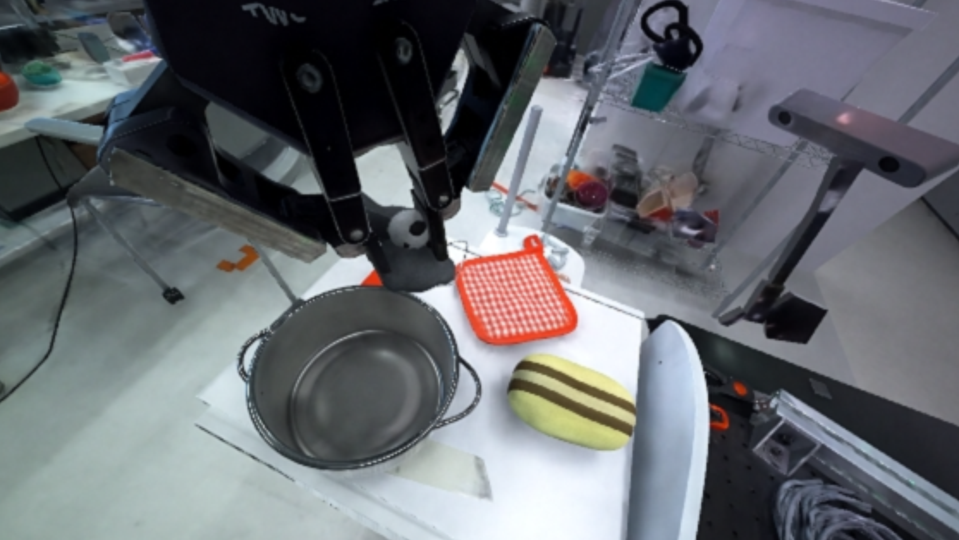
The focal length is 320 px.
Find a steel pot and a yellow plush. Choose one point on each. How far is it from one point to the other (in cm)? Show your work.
Steel pot: at (365, 375), depth ≈ 24.7 cm
Yellow plush: at (607, 418), depth ≈ 20.2 cm
Offset across the image ≈ 16.8 cm
Depth offset = 24.7 − 20.2 = 4.5 cm
Distance = √(offset across the image² + depth offset²) = √(16.8² + 4.5²) = 17.4 cm
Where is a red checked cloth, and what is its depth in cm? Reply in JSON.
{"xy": [502, 282], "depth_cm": 32.3}
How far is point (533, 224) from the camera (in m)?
1.75
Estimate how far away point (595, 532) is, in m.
0.21
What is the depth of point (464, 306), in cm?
29.2
